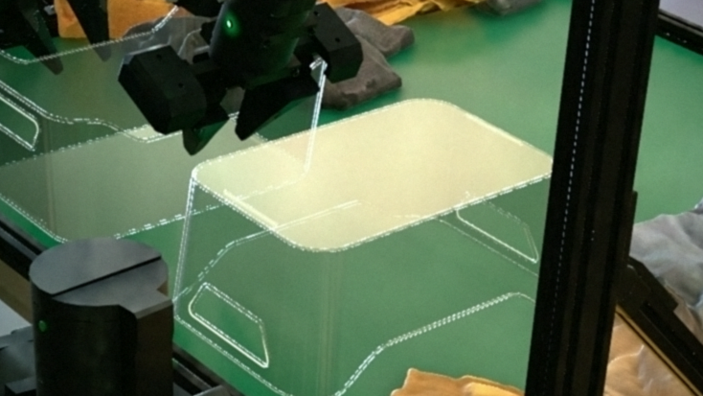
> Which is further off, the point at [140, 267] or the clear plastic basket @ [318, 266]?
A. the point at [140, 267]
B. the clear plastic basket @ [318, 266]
B
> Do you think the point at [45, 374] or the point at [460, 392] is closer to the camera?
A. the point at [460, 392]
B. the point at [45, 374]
B
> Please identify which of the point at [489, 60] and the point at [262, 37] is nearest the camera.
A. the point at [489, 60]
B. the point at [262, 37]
B
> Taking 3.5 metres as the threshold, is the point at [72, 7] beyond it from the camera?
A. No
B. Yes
A
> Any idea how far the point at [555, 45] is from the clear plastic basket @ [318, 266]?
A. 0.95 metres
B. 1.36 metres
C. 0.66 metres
C
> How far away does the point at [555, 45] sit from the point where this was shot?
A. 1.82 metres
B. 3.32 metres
A
